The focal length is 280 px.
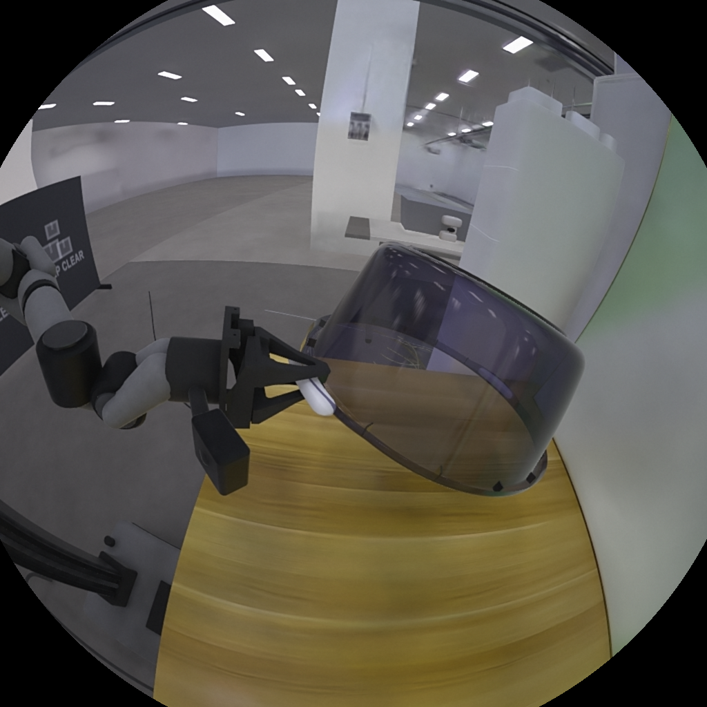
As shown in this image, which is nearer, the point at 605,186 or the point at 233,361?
the point at 233,361

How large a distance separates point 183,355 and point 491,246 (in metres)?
0.544

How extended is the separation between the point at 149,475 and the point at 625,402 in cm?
168.1

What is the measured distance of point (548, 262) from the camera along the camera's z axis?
46.7 centimetres

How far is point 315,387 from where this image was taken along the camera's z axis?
0.237 metres

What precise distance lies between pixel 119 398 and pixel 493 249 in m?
0.612

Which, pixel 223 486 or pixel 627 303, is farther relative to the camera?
pixel 627 303

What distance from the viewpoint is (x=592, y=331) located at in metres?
0.459

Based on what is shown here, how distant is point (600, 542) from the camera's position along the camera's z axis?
0.284 metres

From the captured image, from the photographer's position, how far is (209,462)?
0.140 m

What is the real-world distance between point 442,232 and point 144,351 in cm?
183.9

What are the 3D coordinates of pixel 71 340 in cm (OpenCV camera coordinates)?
(-22.4, -1.0, 13.6)

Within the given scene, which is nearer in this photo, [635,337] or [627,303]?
[635,337]

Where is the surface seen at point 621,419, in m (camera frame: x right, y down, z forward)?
(0.521, 0.128, 0.344)

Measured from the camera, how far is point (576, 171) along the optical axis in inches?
13.23

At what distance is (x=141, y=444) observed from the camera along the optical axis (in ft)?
3.499

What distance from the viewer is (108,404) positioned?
157mm
